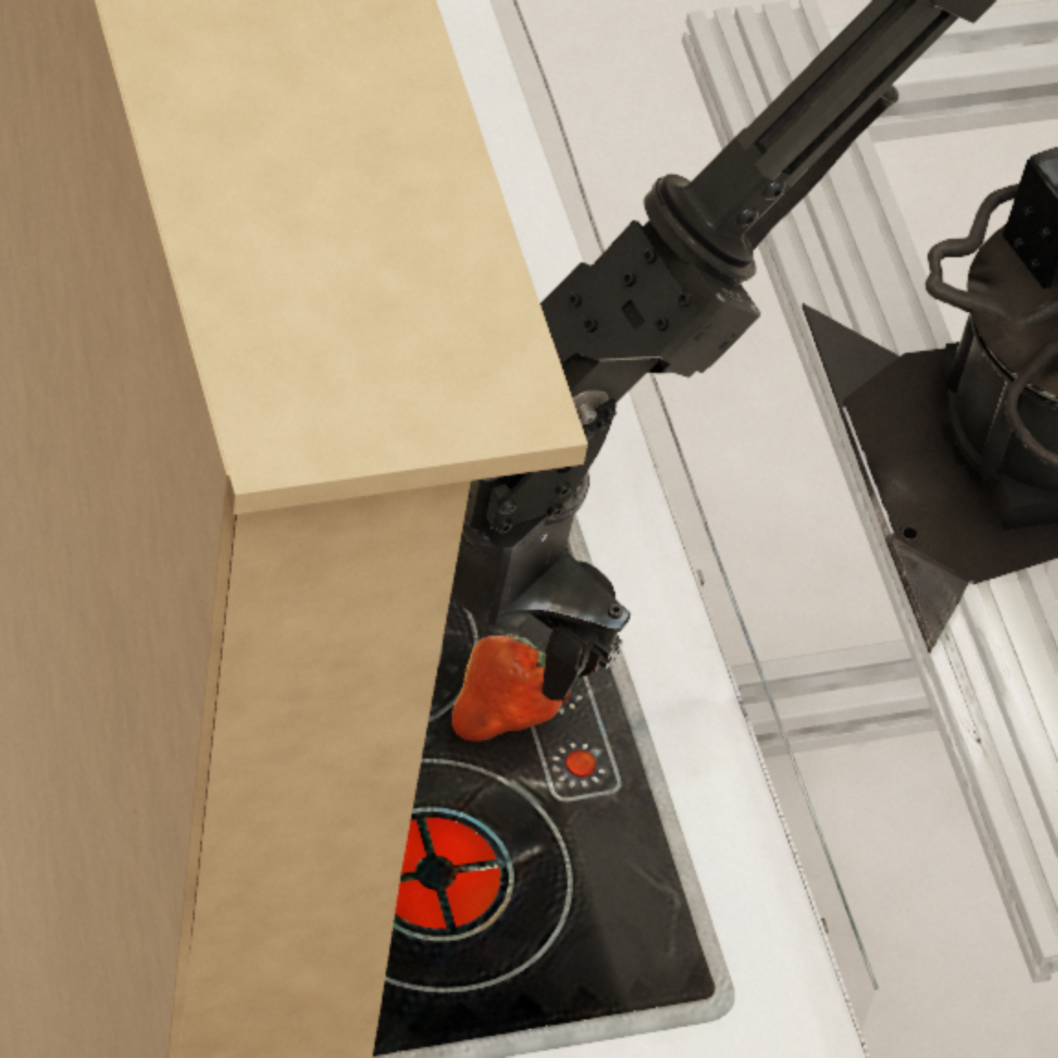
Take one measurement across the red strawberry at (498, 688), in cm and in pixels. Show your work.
Real size ≈ 3.9 cm
Edges: (482, 639), (512, 730)
Size in the image = √((512 − 482)² + (730 − 639)²) = 96 px
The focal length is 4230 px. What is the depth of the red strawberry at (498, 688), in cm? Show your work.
Distance from the camera = focal length × real size ÷ size in the image = 4230 × 3.9 ÷ 96 = 171.8 cm
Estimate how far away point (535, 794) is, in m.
1.692
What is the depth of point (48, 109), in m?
1.487
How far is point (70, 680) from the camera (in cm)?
163.9
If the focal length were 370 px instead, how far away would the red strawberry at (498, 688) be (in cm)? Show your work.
Distance from the camera = focal length × real size ÷ size in the image = 370 × 3.9 ÷ 96 = 15.0 cm
